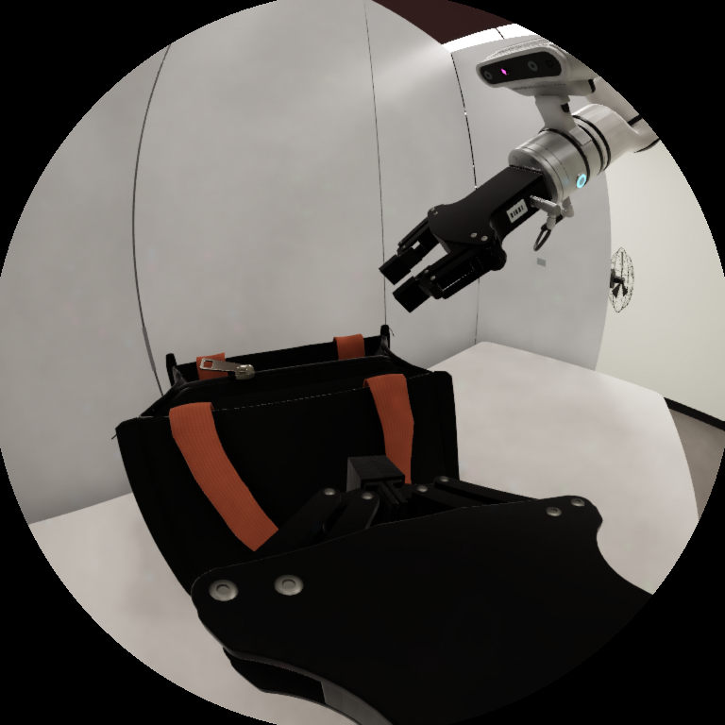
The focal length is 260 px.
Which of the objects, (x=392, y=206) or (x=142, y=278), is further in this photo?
(x=392, y=206)

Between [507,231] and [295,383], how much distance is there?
18.9 centimetres

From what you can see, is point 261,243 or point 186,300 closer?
point 186,300

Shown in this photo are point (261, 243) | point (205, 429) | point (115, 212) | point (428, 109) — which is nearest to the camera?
point (205, 429)

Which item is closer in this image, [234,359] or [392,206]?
[234,359]

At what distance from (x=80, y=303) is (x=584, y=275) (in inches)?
37.69

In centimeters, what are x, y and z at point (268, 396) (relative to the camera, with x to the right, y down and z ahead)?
(-6.5, 2.3, 16.8)

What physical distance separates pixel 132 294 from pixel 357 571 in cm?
33.3

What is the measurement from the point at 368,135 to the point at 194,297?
0.421 meters

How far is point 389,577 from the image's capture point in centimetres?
3.1

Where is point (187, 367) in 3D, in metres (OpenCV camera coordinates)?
(-0.154, 0.005, 0.190)

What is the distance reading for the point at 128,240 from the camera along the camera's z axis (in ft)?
0.591

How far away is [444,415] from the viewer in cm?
19.3

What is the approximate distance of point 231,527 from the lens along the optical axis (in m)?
0.115

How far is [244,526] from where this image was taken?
118 mm

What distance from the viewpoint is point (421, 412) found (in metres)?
0.186

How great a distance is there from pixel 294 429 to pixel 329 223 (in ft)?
1.109

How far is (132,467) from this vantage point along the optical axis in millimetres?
96

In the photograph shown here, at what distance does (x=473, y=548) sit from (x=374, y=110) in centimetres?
61.6

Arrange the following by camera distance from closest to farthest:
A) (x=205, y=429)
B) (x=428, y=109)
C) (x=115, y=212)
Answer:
(x=205, y=429) → (x=115, y=212) → (x=428, y=109)

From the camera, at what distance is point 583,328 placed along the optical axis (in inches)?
19.79

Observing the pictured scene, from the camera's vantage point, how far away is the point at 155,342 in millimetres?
237

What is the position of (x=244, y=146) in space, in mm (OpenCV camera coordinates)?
(-159, -290, 232)
